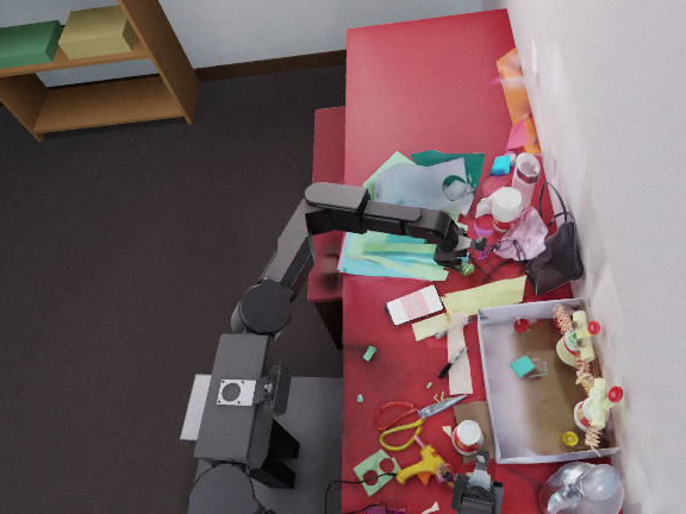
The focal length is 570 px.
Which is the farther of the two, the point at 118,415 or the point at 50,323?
the point at 50,323

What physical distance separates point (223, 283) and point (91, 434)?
0.796 m

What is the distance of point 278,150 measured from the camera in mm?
2943

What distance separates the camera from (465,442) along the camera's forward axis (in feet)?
4.138

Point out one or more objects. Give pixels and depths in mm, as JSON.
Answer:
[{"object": "black shoulder bag", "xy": [561, 262], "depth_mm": 1400}, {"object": "long yellow paper sheet", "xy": [476, 298], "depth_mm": 1479}, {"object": "yellow glue gun", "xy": [442, 469], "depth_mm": 1296}]

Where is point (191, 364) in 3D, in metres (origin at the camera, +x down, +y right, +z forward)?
(0.449, -0.631, 2.404)

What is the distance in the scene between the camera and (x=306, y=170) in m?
2.839

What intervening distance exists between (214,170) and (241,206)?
0.966ft

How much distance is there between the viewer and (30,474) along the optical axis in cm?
228.8

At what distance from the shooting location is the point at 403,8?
289.8 centimetres

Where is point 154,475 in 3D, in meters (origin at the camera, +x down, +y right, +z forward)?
(0.828, -0.713, 2.193)

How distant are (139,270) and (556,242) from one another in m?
1.968

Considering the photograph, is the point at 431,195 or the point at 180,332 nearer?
the point at 431,195

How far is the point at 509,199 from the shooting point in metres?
1.516

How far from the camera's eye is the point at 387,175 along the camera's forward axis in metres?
1.716

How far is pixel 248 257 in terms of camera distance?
8.634 feet

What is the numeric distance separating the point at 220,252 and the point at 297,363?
689 millimetres

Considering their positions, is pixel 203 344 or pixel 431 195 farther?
pixel 203 344
